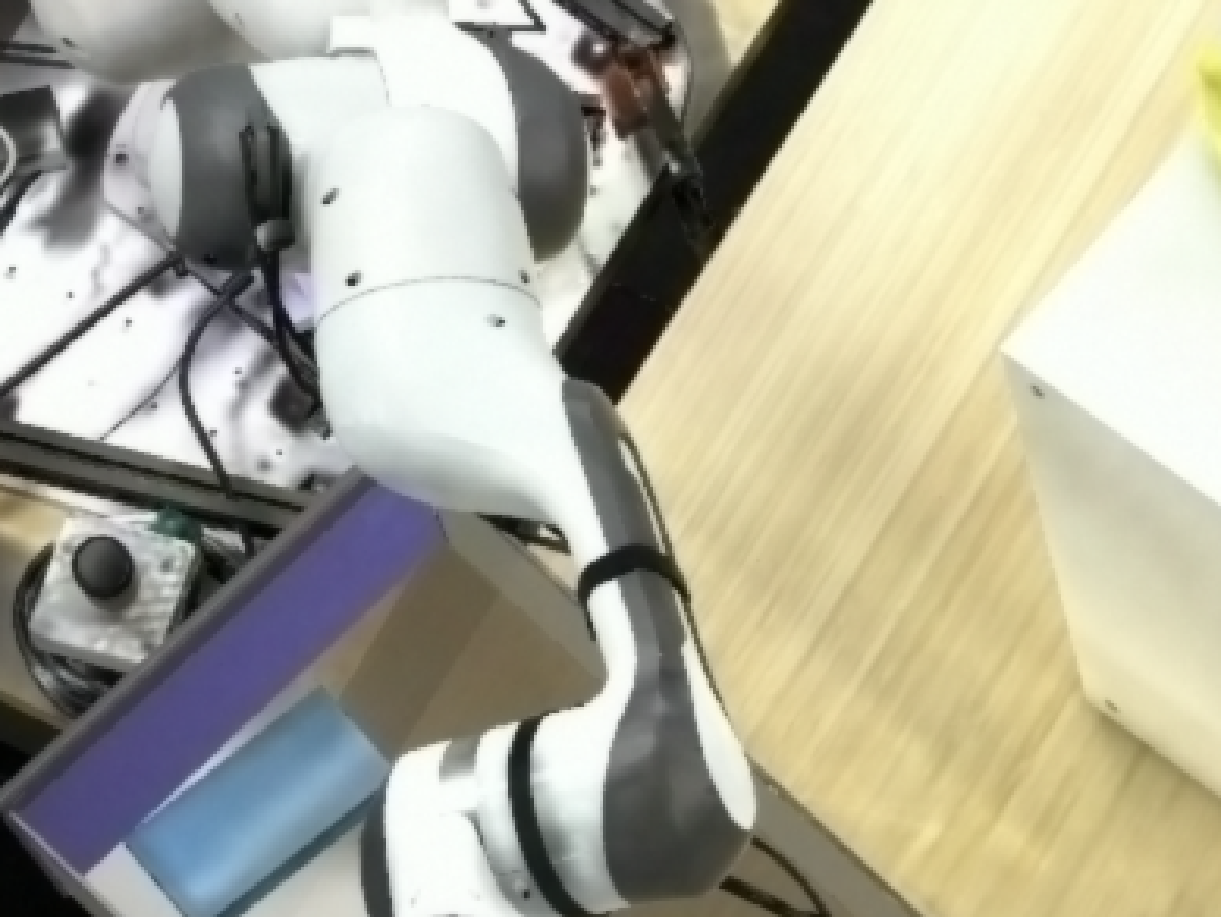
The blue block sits 12.0ft from the camera.
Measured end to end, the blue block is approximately 0.4ft.
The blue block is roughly 0.2ft across.
